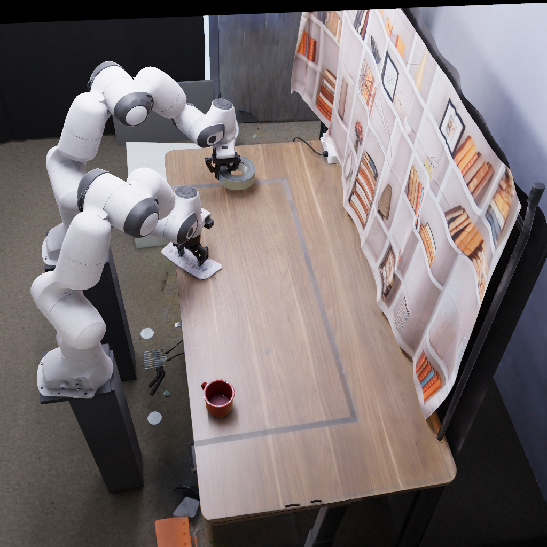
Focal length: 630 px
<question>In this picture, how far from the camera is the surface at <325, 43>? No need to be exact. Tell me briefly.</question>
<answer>Maybe 2.5 metres.</answer>
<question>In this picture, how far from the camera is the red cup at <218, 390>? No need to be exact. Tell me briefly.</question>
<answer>Maybe 1.9 metres.</answer>
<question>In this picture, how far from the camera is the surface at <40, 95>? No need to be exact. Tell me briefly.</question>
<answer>Maybe 3.6 metres.</answer>
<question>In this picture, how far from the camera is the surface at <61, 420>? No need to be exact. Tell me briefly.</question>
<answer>Maybe 2.8 metres.</answer>
